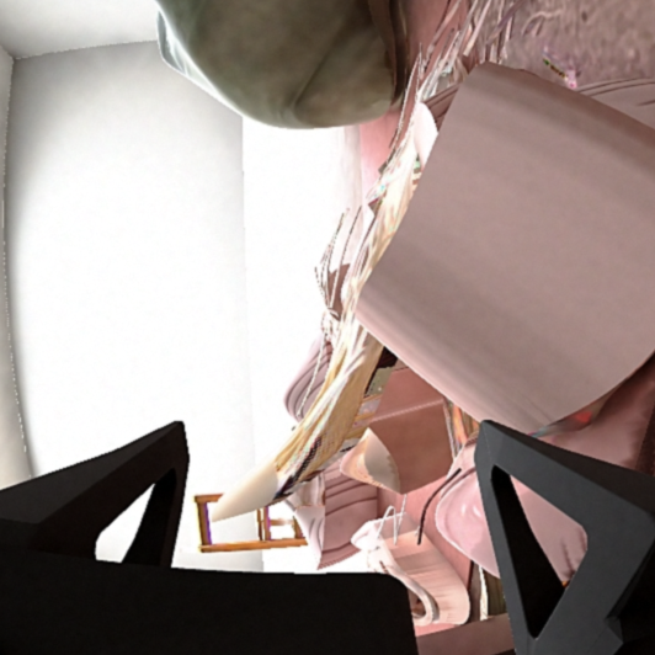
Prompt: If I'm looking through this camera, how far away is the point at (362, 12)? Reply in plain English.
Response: Maybe 67.1 cm.

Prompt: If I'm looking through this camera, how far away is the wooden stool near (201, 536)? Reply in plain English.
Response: Maybe 166.1 cm.

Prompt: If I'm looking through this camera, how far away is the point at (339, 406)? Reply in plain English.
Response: Maybe 46.1 cm.

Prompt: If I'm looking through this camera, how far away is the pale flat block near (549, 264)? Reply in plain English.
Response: Maybe 21.8 cm.

